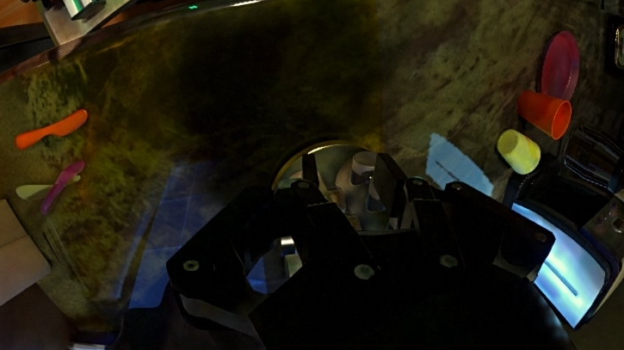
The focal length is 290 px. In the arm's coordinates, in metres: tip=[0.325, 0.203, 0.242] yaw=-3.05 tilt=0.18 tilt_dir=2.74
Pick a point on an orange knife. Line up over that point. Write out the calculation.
Orange knife: at (82, 115)
Spot straight below the gripper: (286, 82)
Gap right in the image ≈ -0.290 m
Gap up in the image ≈ -0.024 m
Image right, in the arm's axes = (cos(yaw), sin(yaw)) = (cos(-3.05), sin(-3.05)) = (-0.996, -0.091)
Image up, in the arm's axes = (-sin(yaw), cos(yaw)) = (0.091, -0.996)
Move = gap right × image right + gap up × image up = -0.290 × (-0.996, -0.091) + (-0.024) × (0.091, -0.996) = (0.287, 0.050) m
Goal = tip + move = (0.325, 0.203) + (0.287, 0.050) = (0.612, 0.253) m
Length of the move = √(0.287² + 0.050²) = 0.291 m
Lined up before the move (within 0.02 m)? 0.291 ≥ 0.02, so no
